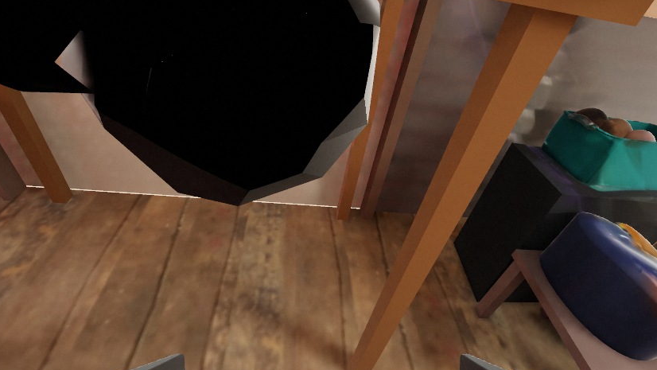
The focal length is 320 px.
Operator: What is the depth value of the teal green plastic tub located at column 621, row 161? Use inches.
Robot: It's about 29.8 inches away.
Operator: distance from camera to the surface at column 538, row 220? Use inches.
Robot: The surface at column 538, row 220 sits about 31.3 inches away.
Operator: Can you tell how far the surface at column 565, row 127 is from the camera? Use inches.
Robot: 33.5 inches.
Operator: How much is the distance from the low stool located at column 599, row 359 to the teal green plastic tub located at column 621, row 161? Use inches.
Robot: It's about 18.4 inches.
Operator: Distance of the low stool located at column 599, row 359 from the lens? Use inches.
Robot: Roughly 24.6 inches from the viewpoint.
